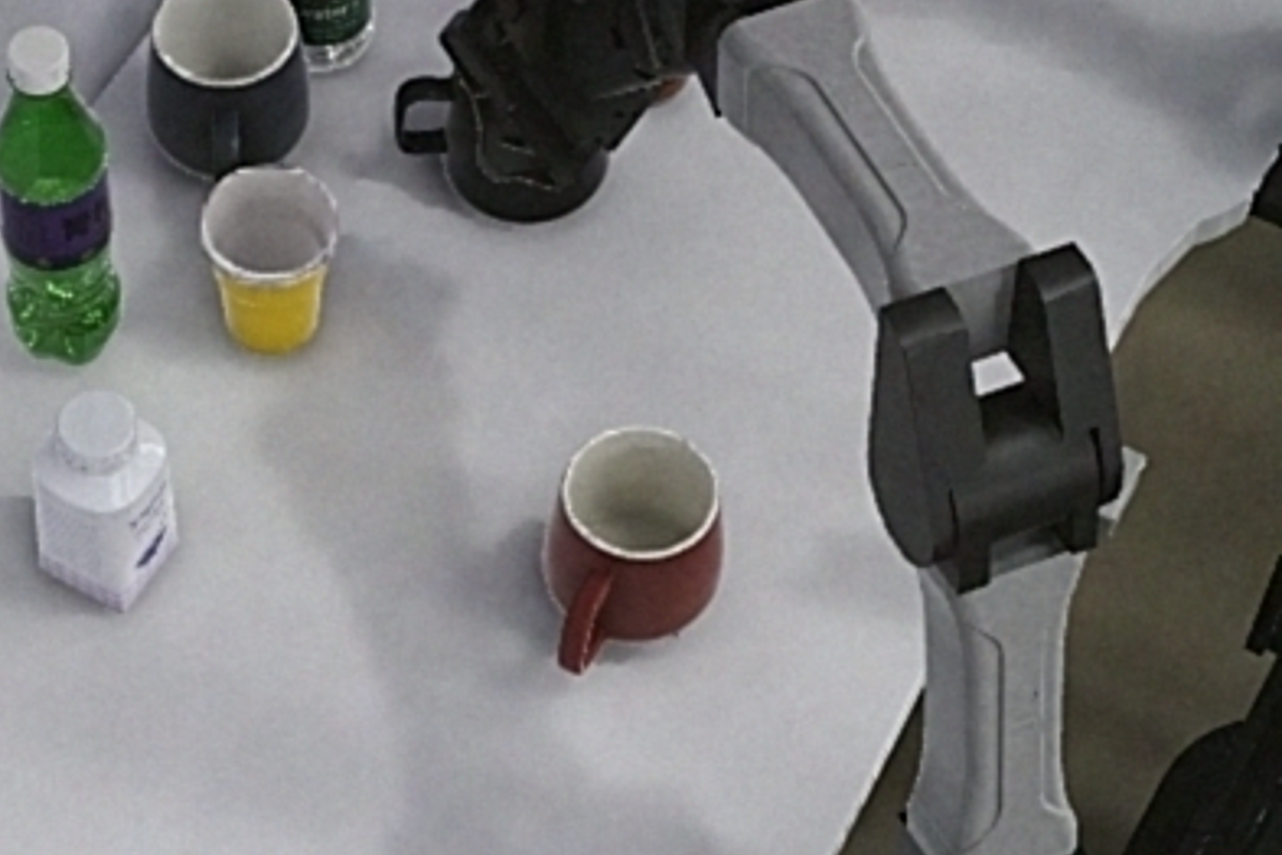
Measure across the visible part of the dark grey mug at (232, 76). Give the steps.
Physical size ≈ 9.0 cm
Edge pixels: (144, 76), (309, 76)
Apparent size = 309 − 144 = 165 px
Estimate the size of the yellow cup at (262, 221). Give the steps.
Physical size ≈ 7.4 cm
Edge pixels: (198, 221), (339, 221)
Apparent size = 339 − 198 = 141 px
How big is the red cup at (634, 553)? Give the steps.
Physical size ≈ 11.1 cm
Edge pixels: (615, 428), (649, 642)
Apparent size = √((649 − 615)² + (642 − 428)²) = 217 px
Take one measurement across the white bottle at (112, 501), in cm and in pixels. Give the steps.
Physical size ≈ 7.2 cm
Edge pixels: (36, 507), (172, 497)
Apparent size = √((172 − 36)² + (507 − 497)²) = 136 px
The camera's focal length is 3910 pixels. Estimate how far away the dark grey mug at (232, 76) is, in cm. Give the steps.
Depth = focal length × physical size ÷ apparent size = 3910 × 9.0 ÷ 165 = 213.3 cm
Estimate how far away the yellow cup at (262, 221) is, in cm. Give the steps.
Depth = focal length × physical size ÷ apparent size = 3910 × 7.4 ÷ 141 = 205.2 cm
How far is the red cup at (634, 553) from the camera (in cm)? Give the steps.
Depth = focal length × physical size ÷ apparent size = 3910 × 11.1 ÷ 217 = 200.0 cm
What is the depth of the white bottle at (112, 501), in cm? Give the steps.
Depth = focal length × physical size ÷ apparent size = 3910 × 7.2 ÷ 136 = 207.0 cm
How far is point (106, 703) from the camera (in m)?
2.022
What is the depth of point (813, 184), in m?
1.694
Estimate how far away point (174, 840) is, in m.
1.980
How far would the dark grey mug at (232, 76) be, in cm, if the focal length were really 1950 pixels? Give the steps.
Depth = focal length × physical size ÷ apparent size = 1950 × 9.0 ÷ 165 = 106.4 cm
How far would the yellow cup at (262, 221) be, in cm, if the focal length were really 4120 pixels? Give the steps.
Depth = focal length × physical size ÷ apparent size = 4120 × 7.4 ÷ 141 = 216.2 cm
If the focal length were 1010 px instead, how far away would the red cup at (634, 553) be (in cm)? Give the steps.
Depth = focal length × physical size ÷ apparent size = 1010 × 11.1 ÷ 217 = 51.7 cm
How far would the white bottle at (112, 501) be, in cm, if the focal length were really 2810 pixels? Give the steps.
Depth = focal length × physical size ÷ apparent size = 2810 × 7.2 ÷ 136 = 148.8 cm
